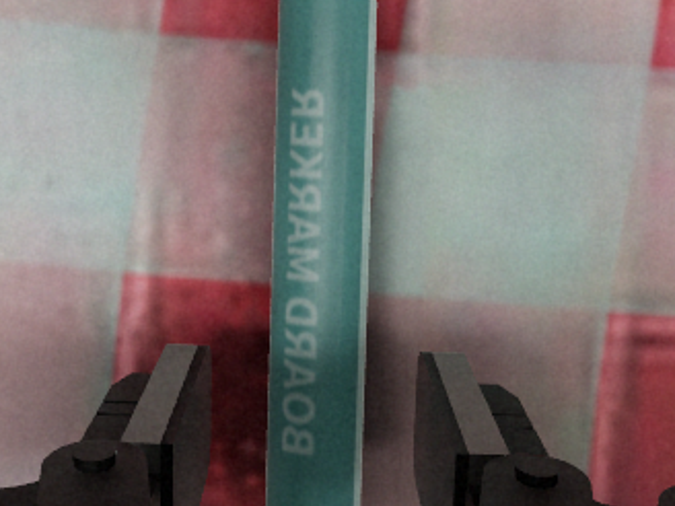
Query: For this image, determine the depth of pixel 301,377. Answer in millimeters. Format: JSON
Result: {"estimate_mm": 155}
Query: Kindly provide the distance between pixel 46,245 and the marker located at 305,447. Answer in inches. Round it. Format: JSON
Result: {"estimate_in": 2}
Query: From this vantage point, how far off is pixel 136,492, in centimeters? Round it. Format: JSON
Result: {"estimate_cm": 11}
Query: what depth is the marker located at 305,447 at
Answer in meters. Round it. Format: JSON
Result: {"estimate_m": 0.16}
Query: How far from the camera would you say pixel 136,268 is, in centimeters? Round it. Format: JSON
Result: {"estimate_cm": 17}
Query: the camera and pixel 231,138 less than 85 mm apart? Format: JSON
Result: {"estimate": false}
